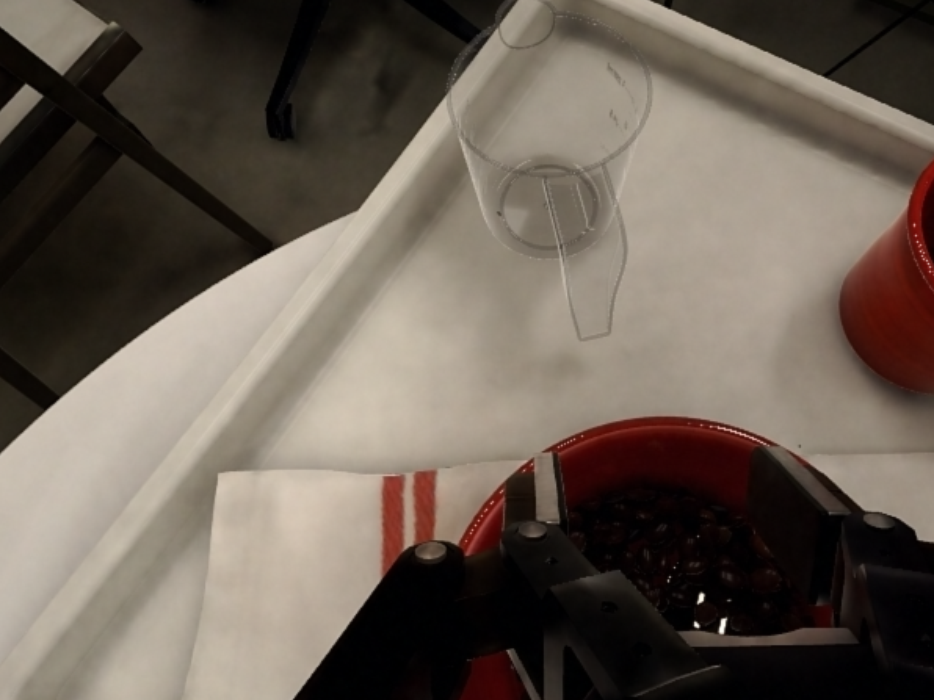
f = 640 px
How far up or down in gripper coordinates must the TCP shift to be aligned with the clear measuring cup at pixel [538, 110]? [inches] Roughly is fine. Shift 4 in up.
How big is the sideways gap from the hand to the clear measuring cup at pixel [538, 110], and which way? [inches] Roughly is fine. It comes to 1 in left.
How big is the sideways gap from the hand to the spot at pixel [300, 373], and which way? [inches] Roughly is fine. It comes to 5 in left.
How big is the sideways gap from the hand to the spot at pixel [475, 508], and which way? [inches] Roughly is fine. It comes to 2 in left.
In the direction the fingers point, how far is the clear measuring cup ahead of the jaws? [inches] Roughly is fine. Approximately 7 in.
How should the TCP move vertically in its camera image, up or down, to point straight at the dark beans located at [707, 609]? Move the hand down.
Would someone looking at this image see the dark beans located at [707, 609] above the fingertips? No.
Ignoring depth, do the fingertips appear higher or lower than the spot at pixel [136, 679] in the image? The fingertips are higher in the image.
